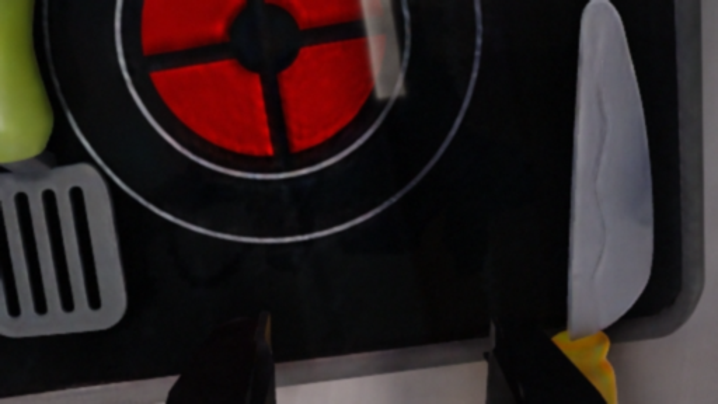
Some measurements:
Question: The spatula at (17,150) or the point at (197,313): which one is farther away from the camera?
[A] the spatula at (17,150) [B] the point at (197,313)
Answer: B

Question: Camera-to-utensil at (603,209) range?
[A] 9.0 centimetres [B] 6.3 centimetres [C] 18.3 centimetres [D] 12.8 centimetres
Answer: C

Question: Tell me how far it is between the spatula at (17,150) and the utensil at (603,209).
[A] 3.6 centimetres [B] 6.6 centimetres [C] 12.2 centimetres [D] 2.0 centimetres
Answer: C

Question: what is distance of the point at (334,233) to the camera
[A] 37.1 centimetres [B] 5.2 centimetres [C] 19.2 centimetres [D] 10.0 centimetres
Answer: C

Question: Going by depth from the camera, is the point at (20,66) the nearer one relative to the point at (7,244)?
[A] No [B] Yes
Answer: B

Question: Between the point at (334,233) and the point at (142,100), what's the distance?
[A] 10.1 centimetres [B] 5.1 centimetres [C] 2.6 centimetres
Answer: B

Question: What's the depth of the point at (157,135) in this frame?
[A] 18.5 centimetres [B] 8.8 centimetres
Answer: A

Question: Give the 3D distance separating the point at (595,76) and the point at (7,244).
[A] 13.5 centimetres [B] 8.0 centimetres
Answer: A

